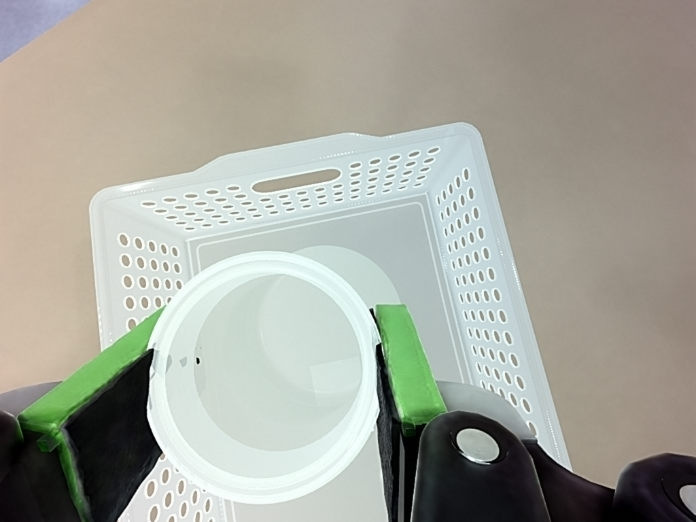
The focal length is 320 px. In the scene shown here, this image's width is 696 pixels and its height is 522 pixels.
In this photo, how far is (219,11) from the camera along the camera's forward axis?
270 mm

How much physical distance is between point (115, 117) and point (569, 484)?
0.335 metres

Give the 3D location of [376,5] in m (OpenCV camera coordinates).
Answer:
(0.023, -0.213, 0.270)

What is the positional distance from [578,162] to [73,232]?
1.279ft

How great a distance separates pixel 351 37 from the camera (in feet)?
0.873

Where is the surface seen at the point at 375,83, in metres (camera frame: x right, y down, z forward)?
(0.022, -0.143, 0.260)

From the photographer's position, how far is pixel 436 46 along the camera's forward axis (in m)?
0.264

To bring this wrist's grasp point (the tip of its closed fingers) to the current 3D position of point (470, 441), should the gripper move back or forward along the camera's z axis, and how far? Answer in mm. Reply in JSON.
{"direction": "back", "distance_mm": 48}

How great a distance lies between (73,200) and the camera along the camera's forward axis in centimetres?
24.8

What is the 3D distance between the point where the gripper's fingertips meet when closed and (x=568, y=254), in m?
0.240

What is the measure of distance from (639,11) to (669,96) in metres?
0.078

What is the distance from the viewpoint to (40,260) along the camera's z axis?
242mm

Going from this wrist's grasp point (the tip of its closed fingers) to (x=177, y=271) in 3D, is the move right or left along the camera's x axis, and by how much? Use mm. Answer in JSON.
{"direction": "left", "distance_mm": 111}

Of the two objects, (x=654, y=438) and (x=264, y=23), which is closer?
(x=654, y=438)

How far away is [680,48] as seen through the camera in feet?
0.864

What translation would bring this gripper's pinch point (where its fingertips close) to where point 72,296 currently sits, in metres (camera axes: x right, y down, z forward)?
(-0.187, 0.005, 0.155)

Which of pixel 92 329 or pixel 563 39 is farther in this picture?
pixel 563 39

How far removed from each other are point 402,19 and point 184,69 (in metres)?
0.183

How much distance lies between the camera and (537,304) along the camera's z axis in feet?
0.775

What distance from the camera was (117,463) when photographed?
0.051 m

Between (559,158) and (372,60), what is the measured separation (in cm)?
16.7

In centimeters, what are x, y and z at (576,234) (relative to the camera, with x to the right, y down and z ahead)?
(17.2, -2.0, 24.3)

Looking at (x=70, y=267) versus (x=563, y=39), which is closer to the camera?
(x=70, y=267)

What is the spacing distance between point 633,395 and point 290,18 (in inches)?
15.28

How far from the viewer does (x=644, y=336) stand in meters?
0.233
